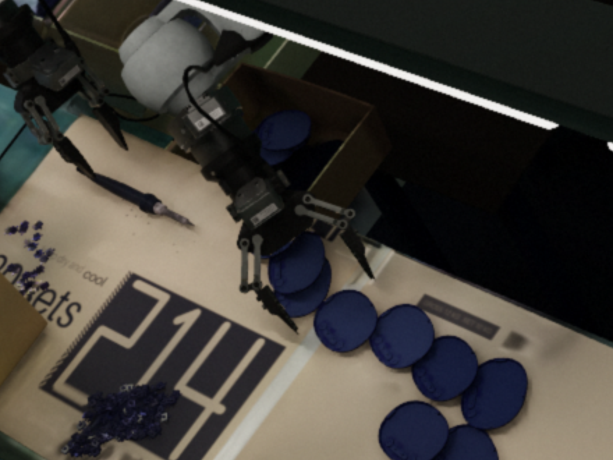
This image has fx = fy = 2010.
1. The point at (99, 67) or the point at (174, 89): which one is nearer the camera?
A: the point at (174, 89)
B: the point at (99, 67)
A: the point at (174, 89)
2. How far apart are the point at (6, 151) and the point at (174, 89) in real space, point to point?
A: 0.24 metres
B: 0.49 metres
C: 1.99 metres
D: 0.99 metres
B: 0.49 metres
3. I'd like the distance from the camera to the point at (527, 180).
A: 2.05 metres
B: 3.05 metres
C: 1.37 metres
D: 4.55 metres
B: 3.05 metres
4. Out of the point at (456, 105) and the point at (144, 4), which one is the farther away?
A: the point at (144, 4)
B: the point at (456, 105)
A: the point at (144, 4)
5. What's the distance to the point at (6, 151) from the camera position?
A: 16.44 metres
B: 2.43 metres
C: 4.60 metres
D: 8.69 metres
B: 2.43 metres
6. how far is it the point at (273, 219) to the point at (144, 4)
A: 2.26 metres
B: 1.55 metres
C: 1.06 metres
B: 1.55 metres
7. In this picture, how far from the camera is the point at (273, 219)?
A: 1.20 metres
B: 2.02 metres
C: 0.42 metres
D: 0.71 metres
B: 2.02 metres
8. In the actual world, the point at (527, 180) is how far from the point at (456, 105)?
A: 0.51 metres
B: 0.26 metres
A: 0.51 metres
